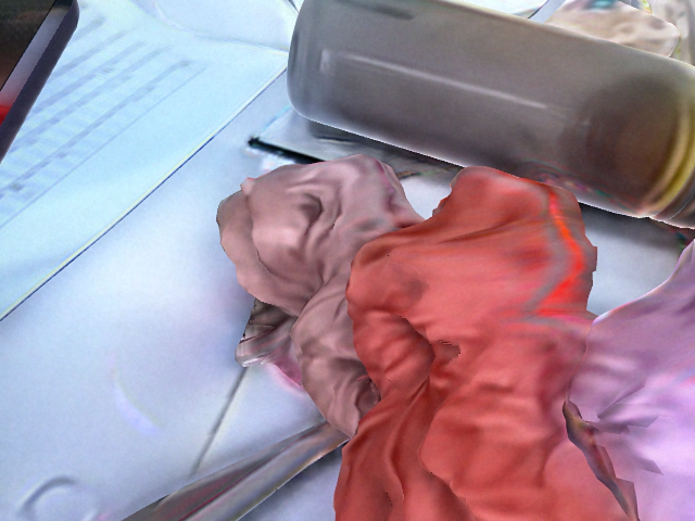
Prompt: For this image, determine the depth of the scissors located at x=236, y=480.
1. 136 millimetres
2. 217 millimetres
3. 553 millimetres
4. 347 millimetres
Response: 2. 217 millimetres

Prompt: Work out how much farther the spot at x=71, y=245 lies from the camera than the spot at x=460, y=322 does.
1. 145 millimetres
2. 87 millimetres
Response: 2. 87 millimetres

Prompt: How far does the spot at x=292, y=378 lie from the point of view of this shot?
1. 248 millimetres
2. 499 millimetres
Response: 1. 248 millimetres

Prompt: Which is at less depth: the spot at x=478, y=255 or the spot at x=604, y=173?
1. the spot at x=604, y=173
2. the spot at x=478, y=255
Response: 2. the spot at x=478, y=255

Prompt: Report the depth value at the red skein located at x=424, y=318.
1. 81 millimetres
2. 175 millimetres
Response: 2. 175 millimetres

Prompt: Estimate how far from the lens the spot at x=694, y=490 is.
1. 143 millimetres
2. 32 millimetres
3. 68 millimetres
Response: 1. 143 millimetres

Prompt: Is the spot at x=542, y=309 less than 400 millimetres out from the lens?
1. No
2. Yes
Response: 2. Yes

Prompt: I'm wondering how far the spot at x=478, y=255 is from the red skein located at x=424, y=318.
Response: 26 millimetres

